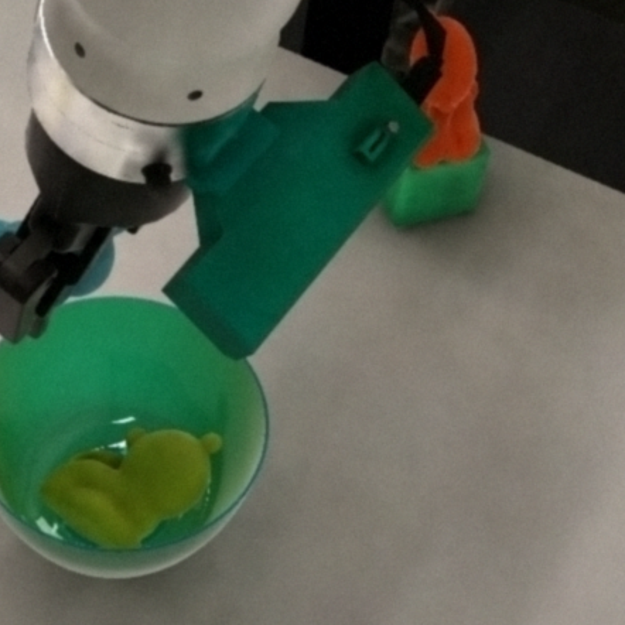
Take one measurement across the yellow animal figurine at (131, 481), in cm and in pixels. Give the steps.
Physical size ≈ 7.8 cm
Edges: (72, 527), (192, 435)
Apparent size = sqrt((192 - 72)^2 + (527 - 435)^2) = 151 px
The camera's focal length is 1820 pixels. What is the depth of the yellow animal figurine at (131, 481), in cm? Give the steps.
Depth = focal length * physical size / apparent size = 1820 * 7.8 / 151 = 94.0 cm
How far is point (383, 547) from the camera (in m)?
0.964
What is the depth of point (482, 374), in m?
1.037
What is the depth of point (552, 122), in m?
1.905
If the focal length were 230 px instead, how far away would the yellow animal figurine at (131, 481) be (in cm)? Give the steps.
Depth = focal length * physical size / apparent size = 230 * 7.8 / 151 = 11.9 cm
